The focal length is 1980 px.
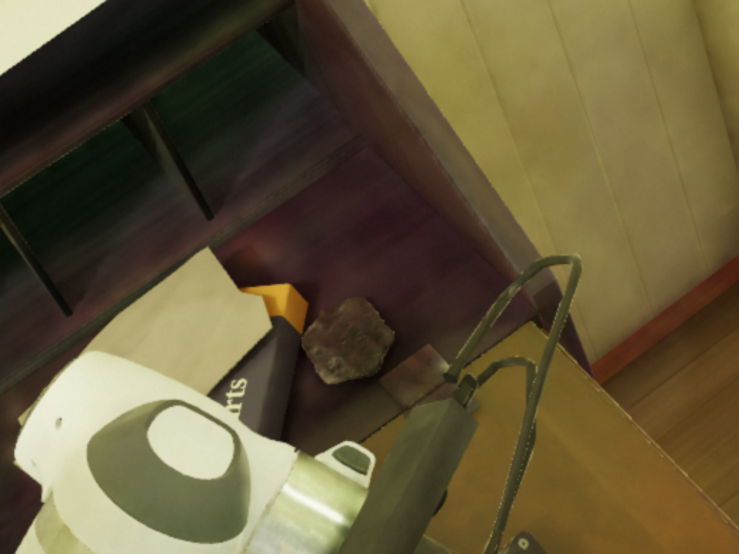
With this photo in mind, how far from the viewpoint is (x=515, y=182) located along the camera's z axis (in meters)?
2.013

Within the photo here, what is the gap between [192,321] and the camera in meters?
1.334

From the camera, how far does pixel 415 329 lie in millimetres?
1315

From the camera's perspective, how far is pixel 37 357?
55.06 inches

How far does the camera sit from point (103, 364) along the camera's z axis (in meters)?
1.065

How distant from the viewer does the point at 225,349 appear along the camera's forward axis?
1309mm

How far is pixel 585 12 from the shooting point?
192.8cm
